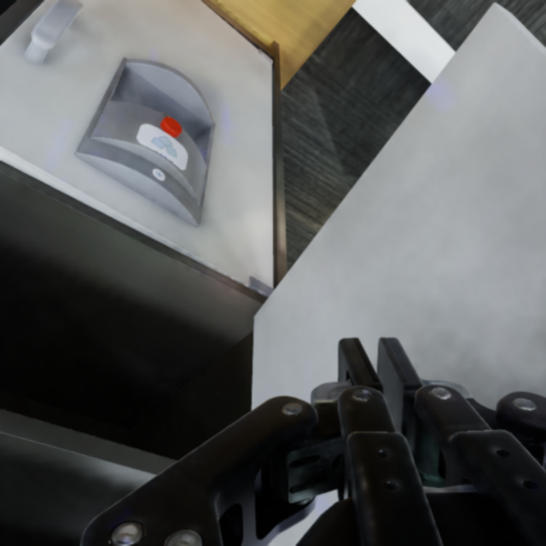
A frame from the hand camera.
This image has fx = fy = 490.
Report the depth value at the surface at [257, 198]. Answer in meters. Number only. 0.508
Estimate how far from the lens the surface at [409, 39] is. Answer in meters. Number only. 1.067
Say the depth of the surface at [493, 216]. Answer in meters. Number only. 0.197
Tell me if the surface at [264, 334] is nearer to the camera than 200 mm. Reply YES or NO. NO
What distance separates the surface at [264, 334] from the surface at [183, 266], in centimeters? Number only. 8.2
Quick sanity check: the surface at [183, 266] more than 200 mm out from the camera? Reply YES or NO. YES
